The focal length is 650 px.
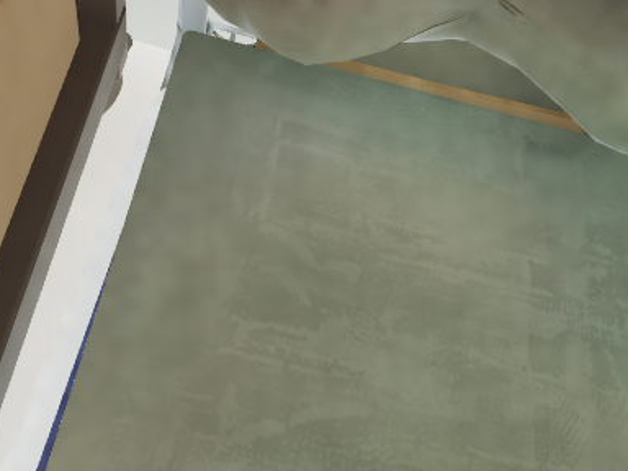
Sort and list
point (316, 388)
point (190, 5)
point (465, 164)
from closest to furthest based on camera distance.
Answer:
point (316, 388) → point (465, 164) → point (190, 5)

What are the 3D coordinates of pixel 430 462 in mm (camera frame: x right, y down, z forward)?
(43, 84, 244)

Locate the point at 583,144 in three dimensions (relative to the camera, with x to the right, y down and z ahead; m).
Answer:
(0.132, -0.045, 0.327)

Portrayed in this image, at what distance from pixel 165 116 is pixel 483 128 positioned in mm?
150

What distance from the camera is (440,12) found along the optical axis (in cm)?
27.8

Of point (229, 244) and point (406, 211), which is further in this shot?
point (406, 211)

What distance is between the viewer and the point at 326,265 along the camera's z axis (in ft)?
0.870

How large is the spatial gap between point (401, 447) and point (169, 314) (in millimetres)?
99

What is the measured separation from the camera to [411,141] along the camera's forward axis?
30.1 centimetres

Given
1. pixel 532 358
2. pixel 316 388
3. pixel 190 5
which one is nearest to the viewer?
pixel 316 388

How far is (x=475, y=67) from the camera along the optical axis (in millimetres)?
368

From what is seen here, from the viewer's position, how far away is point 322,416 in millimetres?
240

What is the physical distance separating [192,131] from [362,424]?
13.8cm

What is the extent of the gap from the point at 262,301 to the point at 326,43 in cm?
10.5

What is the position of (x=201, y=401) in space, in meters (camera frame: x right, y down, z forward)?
(-0.040, 0.060, 0.231)

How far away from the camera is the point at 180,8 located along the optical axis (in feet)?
1.769

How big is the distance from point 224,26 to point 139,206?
365 mm

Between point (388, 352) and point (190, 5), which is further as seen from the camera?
point (190, 5)

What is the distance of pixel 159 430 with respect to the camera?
223 millimetres

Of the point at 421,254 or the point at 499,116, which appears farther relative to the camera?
the point at 499,116

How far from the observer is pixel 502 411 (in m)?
0.259

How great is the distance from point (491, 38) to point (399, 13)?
49mm

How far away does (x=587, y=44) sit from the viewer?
25.6cm
